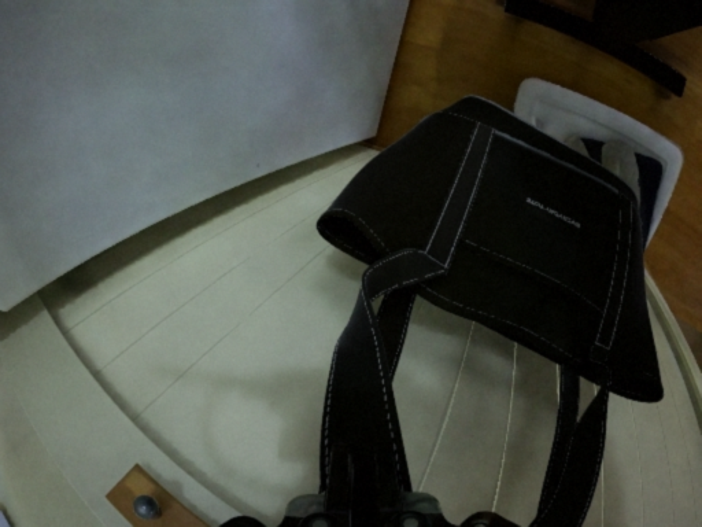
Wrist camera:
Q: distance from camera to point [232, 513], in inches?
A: 7.2 in
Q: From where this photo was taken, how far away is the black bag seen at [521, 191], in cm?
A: 35.7 cm
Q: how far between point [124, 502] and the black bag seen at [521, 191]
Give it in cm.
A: 51.6 cm
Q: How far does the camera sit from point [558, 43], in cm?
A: 68.3 cm
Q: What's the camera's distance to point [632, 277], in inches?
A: 12.3 in
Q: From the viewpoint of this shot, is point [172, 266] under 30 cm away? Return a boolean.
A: false
